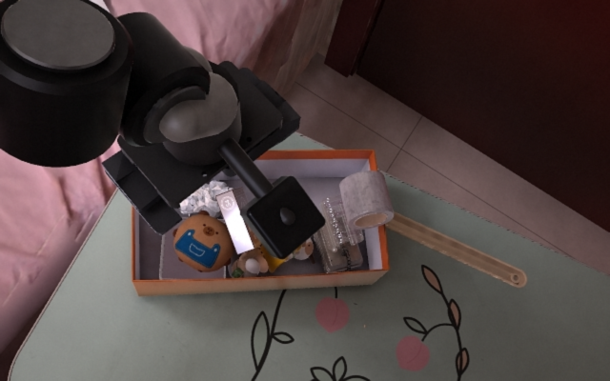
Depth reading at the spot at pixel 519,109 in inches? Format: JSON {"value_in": 48.2}
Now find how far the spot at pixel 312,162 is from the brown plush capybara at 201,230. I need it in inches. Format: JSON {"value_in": 5.6}
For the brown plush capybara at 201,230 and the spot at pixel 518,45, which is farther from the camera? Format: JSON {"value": "spot at pixel 518,45"}
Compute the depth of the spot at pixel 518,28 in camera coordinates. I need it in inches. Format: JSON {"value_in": 42.2}
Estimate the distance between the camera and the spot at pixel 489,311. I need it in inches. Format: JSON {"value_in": 27.3}
